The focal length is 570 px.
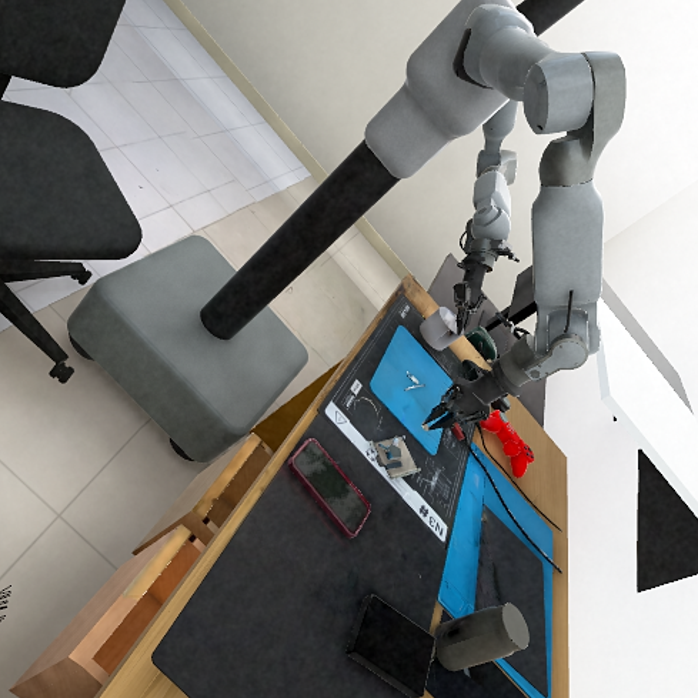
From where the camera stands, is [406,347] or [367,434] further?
[406,347]

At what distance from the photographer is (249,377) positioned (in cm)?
173.6

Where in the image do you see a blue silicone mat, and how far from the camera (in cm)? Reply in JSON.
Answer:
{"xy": [471, 508], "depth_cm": 113.2}

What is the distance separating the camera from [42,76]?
1.35 meters

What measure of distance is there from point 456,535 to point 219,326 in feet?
3.20

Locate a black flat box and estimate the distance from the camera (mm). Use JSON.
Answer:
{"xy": [406, 657], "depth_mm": 757}

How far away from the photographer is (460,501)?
1113 mm

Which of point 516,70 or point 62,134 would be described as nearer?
point 516,70

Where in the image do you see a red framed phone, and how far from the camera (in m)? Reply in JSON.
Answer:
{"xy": [349, 518], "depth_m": 0.844}

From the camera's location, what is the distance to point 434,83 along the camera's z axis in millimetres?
1172

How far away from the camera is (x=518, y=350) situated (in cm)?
95.1

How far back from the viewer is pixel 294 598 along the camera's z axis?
0.71m

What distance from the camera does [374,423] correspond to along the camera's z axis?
41.51 inches

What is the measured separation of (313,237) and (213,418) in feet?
1.85

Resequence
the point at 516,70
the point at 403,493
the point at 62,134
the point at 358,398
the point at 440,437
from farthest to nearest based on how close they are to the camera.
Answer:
1. the point at 62,134
2. the point at 440,437
3. the point at 358,398
4. the point at 403,493
5. the point at 516,70

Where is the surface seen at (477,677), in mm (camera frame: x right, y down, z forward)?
(200, 511, 868)

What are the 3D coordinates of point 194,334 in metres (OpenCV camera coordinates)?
(-0.453, -0.041, 1.671)

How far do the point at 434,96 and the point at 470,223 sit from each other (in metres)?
0.38

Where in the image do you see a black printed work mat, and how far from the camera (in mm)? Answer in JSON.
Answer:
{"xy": [358, 424], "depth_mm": 1016}

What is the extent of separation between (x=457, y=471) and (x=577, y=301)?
17.91 inches

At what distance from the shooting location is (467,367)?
4.756 feet
